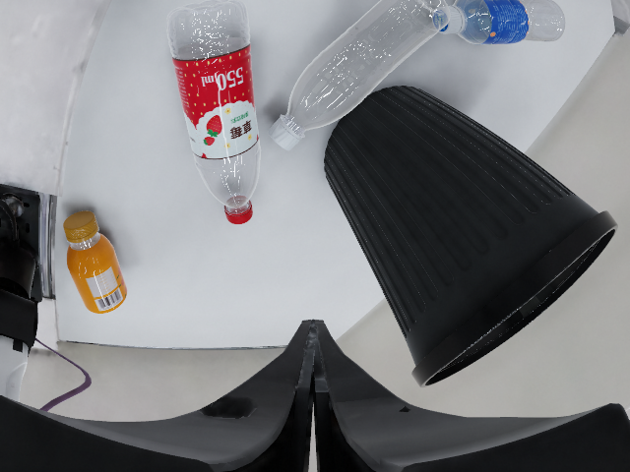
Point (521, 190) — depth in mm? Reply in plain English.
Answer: The camera is 192 millimeters from point (521, 190).
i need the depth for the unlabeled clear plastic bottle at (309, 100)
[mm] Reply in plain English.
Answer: 260 millimeters or so.
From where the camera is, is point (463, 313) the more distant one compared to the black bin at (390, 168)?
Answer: no
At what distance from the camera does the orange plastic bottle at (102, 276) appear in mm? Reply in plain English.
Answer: About 297 millimeters.
